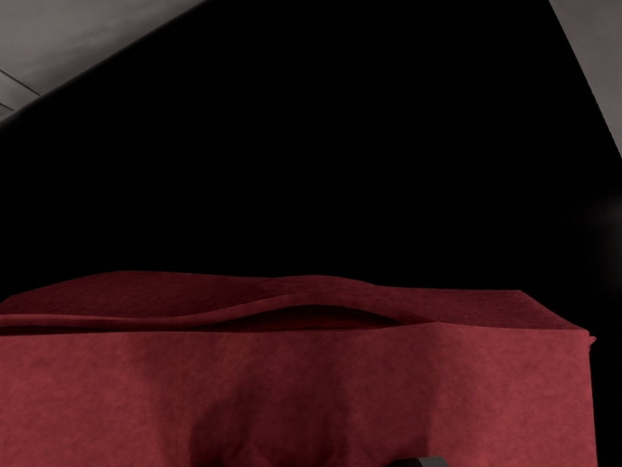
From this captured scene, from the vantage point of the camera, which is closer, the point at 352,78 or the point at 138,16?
the point at 352,78

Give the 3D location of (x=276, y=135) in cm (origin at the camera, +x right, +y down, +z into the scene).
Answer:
(-1.8, -5.3, 22.4)

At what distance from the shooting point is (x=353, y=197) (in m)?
0.23

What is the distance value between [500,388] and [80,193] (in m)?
0.21

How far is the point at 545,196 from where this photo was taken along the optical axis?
0.24 m

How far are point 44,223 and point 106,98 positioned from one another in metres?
0.07

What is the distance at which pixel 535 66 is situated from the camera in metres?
0.23

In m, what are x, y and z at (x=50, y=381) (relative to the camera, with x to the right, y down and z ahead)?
(-0.059, 0.033, 0.094)

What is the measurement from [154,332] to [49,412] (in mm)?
28

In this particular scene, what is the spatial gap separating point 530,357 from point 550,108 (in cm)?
18.3

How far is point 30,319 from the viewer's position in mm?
102

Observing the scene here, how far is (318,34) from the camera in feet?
0.74

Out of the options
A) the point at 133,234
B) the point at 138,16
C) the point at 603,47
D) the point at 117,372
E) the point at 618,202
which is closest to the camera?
the point at 117,372

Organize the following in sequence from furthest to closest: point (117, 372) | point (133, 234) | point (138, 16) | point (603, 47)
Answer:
point (603, 47) → point (138, 16) → point (133, 234) → point (117, 372)

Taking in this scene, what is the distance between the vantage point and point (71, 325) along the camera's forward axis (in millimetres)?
102

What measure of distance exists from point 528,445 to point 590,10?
33.32 inches

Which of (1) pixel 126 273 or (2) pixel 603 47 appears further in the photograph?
(2) pixel 603 47

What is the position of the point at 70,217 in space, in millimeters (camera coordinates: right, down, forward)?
(-122, -8, 213)

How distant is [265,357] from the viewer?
0.08 metres

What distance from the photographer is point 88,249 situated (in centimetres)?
21.3

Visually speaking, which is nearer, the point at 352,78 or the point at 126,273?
the point at 126,273

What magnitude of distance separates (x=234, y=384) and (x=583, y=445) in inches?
3.48

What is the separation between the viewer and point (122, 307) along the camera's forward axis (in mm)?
105
